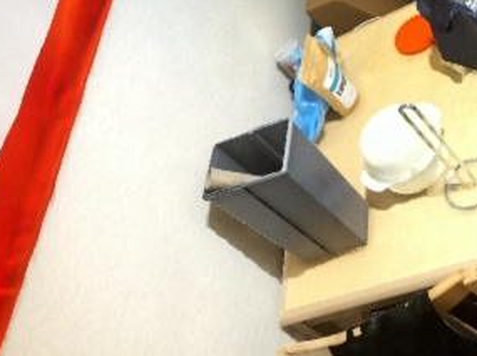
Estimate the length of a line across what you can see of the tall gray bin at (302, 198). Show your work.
Real size ≈ 23.0 cm
Opposite edges: (252, 227), (329, 160)
Size in the image = √((329 - 252)² + (227 - 160)²) = 102 px
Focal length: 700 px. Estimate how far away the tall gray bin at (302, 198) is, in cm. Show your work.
Depth = focal length · real size / size in the image = 700 · 23.0 / 102 = 157.8 cm
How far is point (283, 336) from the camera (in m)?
1.67
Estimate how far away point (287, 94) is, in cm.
210.6
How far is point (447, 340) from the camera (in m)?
1.36
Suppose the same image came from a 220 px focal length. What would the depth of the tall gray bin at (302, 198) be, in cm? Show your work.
Depth = focal length · real size / size in the image = 220 · 23.0 / 102 = 49.6 cm
